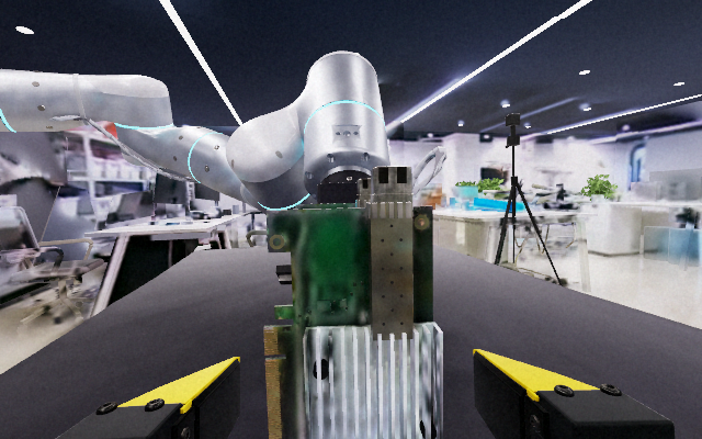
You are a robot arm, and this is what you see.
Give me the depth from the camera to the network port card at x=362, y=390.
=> 11.5 centimetres
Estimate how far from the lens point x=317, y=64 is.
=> 38.9 centimetres
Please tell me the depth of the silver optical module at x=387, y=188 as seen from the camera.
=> 10.4 centimetres
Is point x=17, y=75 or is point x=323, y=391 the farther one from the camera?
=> point x=17, y=75
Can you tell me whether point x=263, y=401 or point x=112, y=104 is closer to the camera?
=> point x=263, y=401
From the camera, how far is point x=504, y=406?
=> 8.3 centimetres
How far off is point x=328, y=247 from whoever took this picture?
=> 11.4 centimetres
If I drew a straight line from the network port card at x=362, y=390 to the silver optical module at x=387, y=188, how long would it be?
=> 7.7 centimetres
